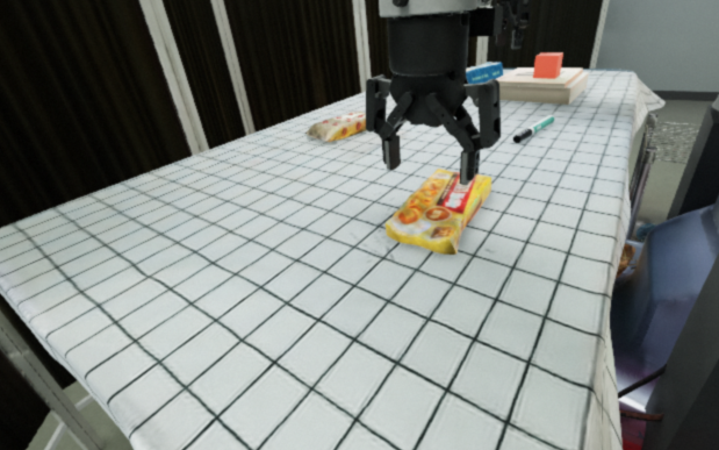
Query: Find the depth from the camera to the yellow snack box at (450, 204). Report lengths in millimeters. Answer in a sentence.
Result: The distance from the camera to the yellow snack box at (450, 204) is 400 millimeters.
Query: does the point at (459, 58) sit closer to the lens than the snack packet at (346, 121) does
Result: Yes
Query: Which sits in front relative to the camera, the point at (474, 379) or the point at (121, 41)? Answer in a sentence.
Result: Of the two, the point at (474, 379) and the point at (121, 41), the one nearest the camera is the point at (474, 379).
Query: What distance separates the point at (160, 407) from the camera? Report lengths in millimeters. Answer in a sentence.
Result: Looking through the camera, the point at (160, 407) is about 248 millimeters away.
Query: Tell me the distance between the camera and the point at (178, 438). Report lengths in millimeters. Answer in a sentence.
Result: In this image, the depth of the point at (178, 438) is roughly 229 millimeters.
